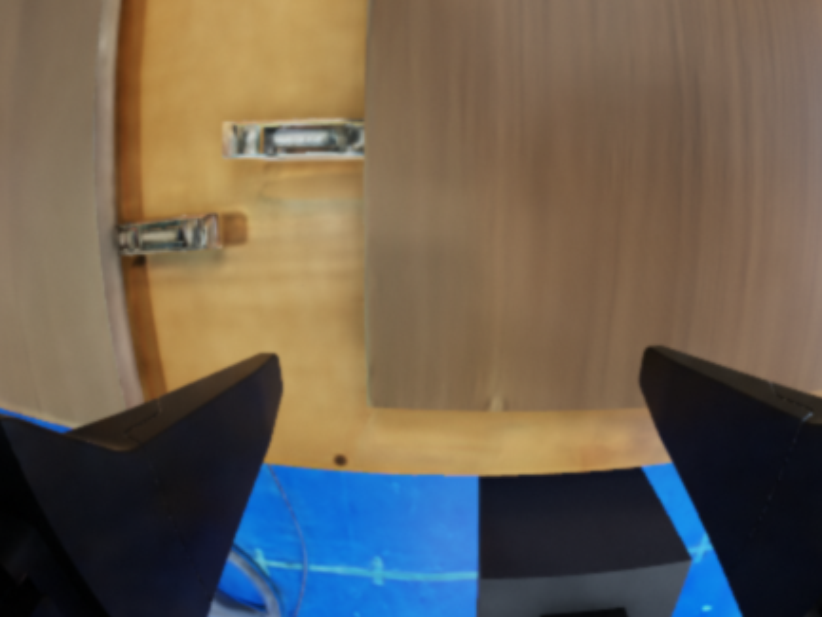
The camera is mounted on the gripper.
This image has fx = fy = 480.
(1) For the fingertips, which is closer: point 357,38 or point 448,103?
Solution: point 448,103
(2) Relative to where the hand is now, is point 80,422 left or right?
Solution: left
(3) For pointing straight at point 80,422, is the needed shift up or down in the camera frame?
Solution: down
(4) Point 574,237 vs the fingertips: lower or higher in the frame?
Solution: higher
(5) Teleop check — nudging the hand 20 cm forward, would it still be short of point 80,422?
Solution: no
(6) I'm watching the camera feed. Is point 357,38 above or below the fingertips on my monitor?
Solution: above
